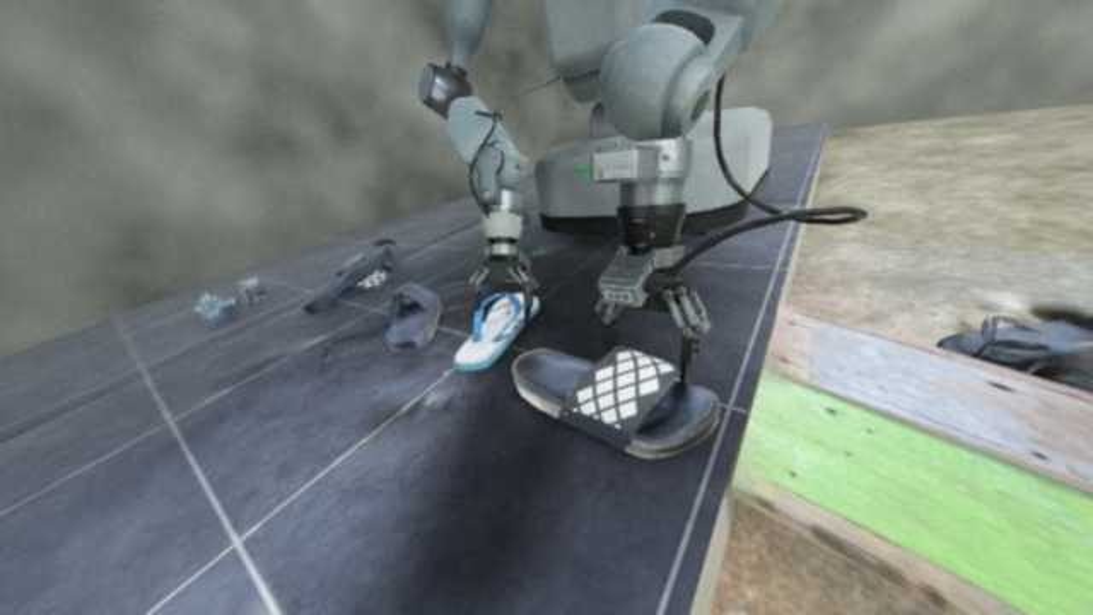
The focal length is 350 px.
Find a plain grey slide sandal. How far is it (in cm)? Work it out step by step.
Pixel: (405, 318)
Opposite edges: (389, 316), (438, 318)
Apparent size = √((438 - 389)² + (318 - 316)²) = 49 px
True size ≈ 11.1 cm
Depth = focal length × true size / apparent size = 350 × 11.1 / 49 = 79.3 cm
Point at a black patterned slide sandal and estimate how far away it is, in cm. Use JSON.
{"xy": [613, 409], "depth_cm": 39.1}
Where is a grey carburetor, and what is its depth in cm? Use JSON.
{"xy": [207, 303], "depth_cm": 102.2}
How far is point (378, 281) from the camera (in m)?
1.020
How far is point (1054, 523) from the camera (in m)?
0.321
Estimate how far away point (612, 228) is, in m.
0.903
